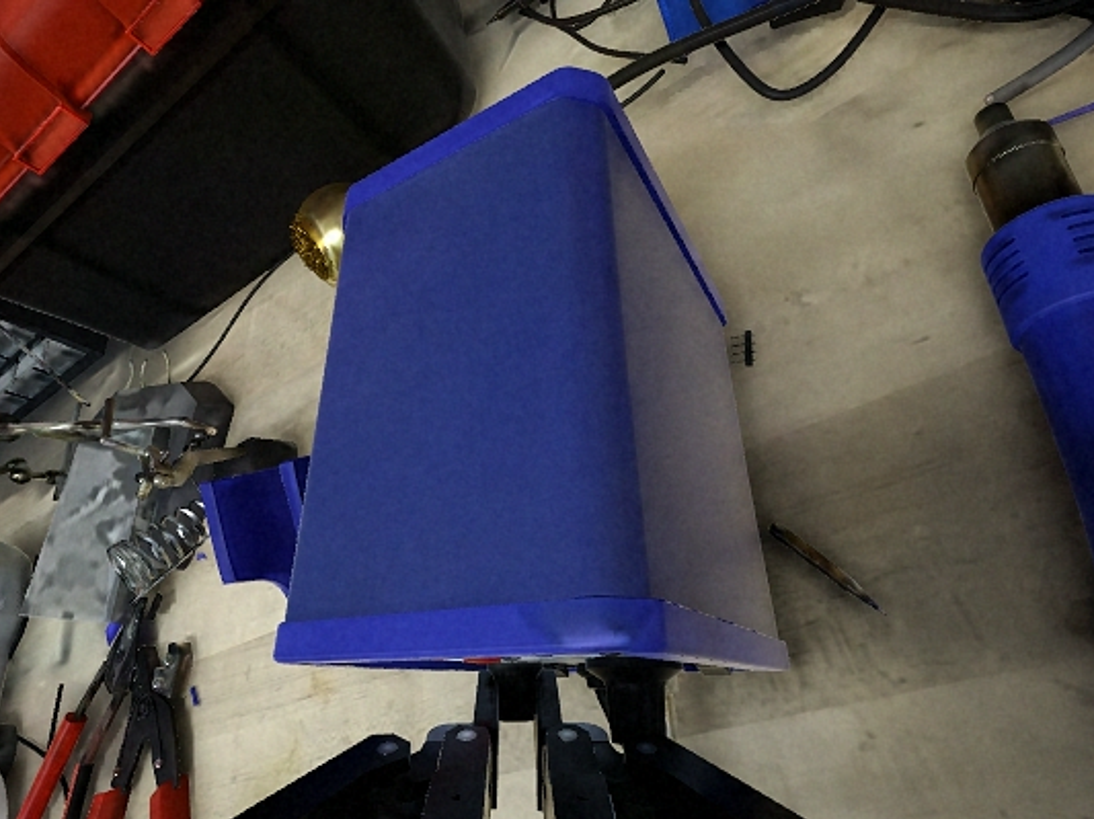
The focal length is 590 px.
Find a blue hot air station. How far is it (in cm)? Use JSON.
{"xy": [530, 397], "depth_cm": 12.5}
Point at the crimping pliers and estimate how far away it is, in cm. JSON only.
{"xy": [35, 799], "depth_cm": 39.1}
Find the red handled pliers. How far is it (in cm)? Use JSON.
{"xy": [152, 707], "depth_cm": 36.5}
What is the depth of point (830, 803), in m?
0.185
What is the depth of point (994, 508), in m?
0.189
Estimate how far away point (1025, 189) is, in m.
0.191
